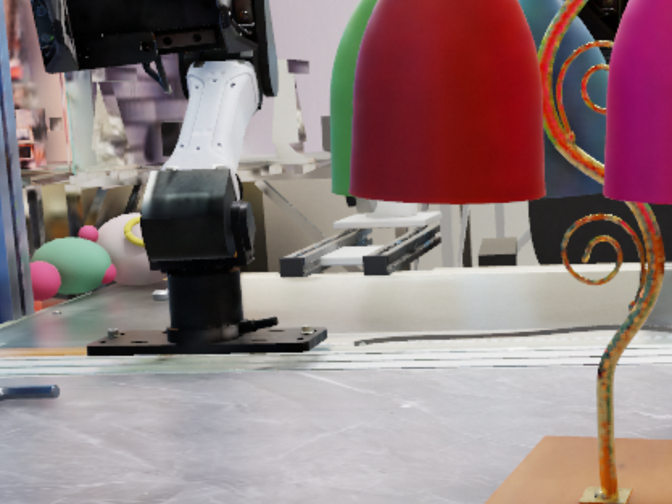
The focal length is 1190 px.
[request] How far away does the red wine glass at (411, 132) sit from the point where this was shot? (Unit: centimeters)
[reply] 46.4 cm.
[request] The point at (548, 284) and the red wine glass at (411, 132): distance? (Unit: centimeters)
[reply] 93.5 cm.
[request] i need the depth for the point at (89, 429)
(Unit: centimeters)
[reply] 89.1 cm.
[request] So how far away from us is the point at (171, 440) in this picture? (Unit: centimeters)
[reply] 84.1 cm.
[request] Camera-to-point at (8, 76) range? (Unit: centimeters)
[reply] 140.3 cm.
